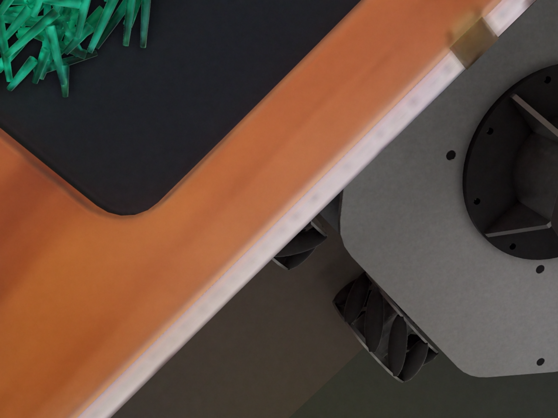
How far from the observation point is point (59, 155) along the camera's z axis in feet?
0.845

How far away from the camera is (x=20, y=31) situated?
236 millimetres

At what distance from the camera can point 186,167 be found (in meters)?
0.271

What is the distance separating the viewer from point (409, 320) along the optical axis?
105.3cm

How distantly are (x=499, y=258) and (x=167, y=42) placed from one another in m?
0.700

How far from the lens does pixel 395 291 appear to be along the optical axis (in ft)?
2.760

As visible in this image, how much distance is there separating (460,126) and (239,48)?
0.569 m

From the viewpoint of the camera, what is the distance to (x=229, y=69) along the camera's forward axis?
0.260 meters

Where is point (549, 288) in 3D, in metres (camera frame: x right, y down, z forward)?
(0.360, 0.106, 0.894)

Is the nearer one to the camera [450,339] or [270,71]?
[270,71]

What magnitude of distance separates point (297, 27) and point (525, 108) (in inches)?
22.21

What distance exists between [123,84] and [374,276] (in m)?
0.614

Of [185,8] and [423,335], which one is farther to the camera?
[423,335]

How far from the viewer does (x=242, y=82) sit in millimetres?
263

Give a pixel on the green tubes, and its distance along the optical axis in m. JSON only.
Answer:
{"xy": [57, 21], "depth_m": 0.237}

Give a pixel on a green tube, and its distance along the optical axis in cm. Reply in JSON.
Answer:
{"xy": [143, 31], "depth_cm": 24.3}

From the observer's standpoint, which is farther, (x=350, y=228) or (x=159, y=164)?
(x=350, y=228)

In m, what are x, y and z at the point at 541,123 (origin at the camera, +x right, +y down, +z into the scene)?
(0.291, -0.096, 0.744)

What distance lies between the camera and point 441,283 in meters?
0.853
